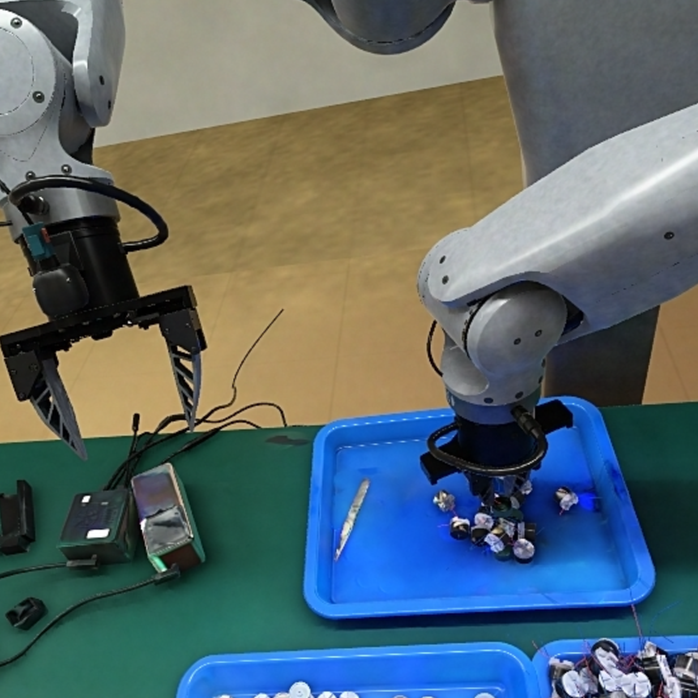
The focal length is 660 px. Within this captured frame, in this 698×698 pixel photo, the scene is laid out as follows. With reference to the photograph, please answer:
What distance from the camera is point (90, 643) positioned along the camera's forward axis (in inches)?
26.60

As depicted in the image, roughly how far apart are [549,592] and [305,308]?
1810mm

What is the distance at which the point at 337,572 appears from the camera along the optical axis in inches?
27.30

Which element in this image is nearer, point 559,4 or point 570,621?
point 559,4

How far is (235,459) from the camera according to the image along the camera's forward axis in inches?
33.24

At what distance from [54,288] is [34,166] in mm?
88

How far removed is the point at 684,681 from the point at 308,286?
6.788 feet

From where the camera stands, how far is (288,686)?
60.3 cm

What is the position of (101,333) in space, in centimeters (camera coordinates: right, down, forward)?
(-17.8, -1.1, 46.6)

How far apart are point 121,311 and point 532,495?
48.8 centimetres

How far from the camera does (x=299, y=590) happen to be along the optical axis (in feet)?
2.253

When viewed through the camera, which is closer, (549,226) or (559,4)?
(549,226)

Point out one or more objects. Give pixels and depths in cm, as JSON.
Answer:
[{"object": "black control box", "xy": [106, 540], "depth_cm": 72.1}]

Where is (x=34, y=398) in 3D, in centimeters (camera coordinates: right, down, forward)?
(-22.9, 3.6, 46.7)

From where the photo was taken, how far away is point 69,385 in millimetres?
2257

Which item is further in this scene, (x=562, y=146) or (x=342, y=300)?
(x=342, y=300)

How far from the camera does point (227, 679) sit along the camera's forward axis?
609 millimetres

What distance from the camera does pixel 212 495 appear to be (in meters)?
0.806
